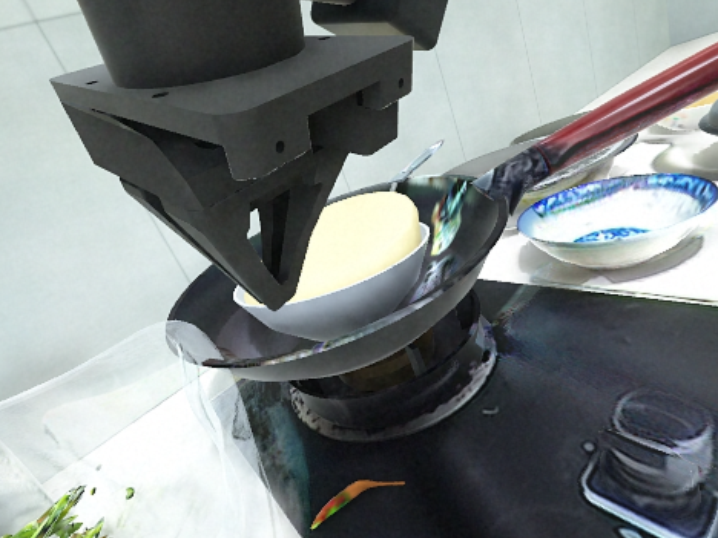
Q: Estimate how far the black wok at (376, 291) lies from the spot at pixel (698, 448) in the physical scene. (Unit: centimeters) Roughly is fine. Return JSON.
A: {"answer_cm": 20}
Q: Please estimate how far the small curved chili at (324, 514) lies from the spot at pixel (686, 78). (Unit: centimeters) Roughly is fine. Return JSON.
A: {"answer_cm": 38}
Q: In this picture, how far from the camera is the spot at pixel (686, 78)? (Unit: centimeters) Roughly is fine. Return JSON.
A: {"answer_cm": 28}
